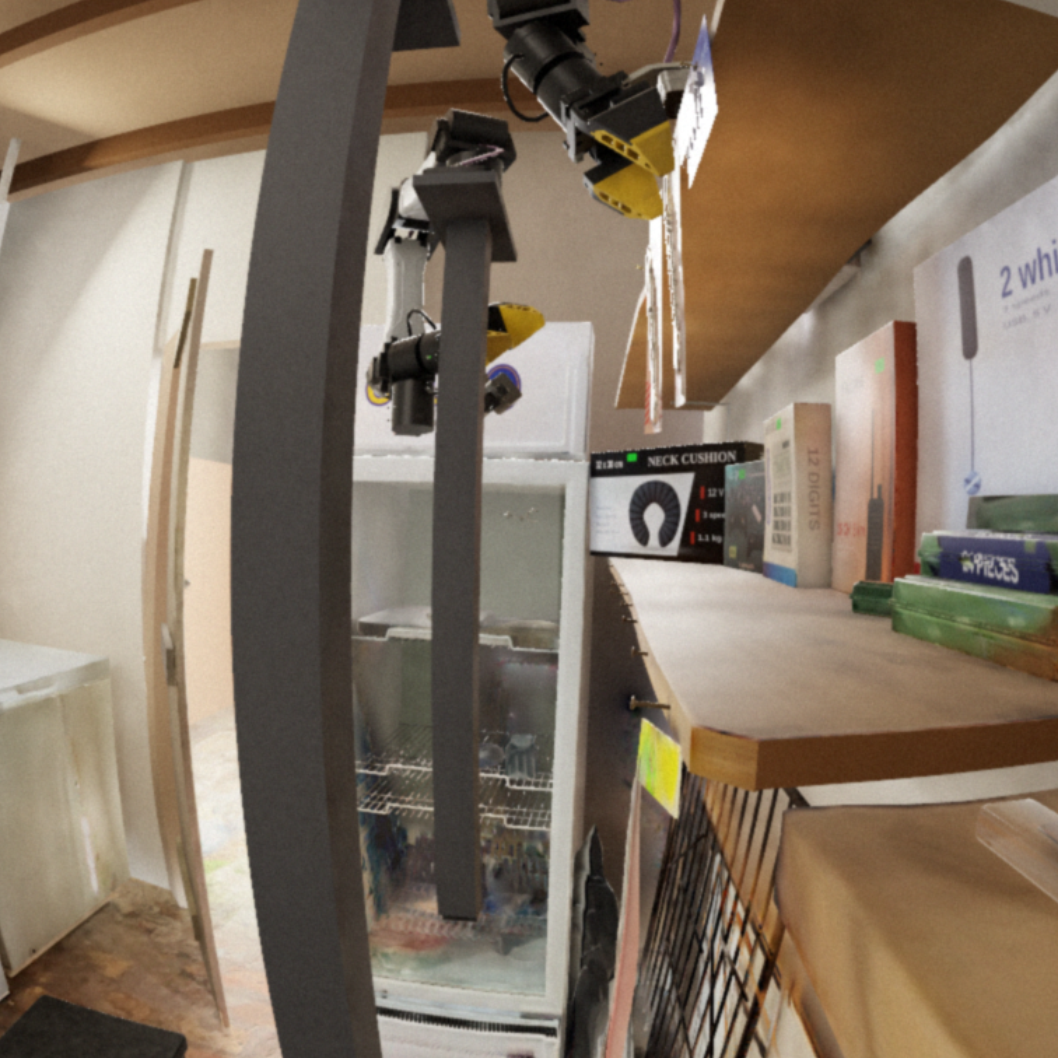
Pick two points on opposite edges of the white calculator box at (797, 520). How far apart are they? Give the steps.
Physical span: about 19.4 cm
Edges: (797, 403), (797, 587)
Span in the image = 587 - 403 = 184 px
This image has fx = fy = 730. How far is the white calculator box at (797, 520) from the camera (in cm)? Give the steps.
Depth = focal length * physical span / span in the image = 730 * 19.4 / 184 = 77.0 cm
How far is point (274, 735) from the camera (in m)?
0.286
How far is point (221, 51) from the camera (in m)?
1.477
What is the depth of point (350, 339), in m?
0.312
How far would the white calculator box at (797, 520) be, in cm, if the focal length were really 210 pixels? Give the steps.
Depth = focal length * physical span / span in the image = 210 * 19.4 / 184 = 22.1 cm
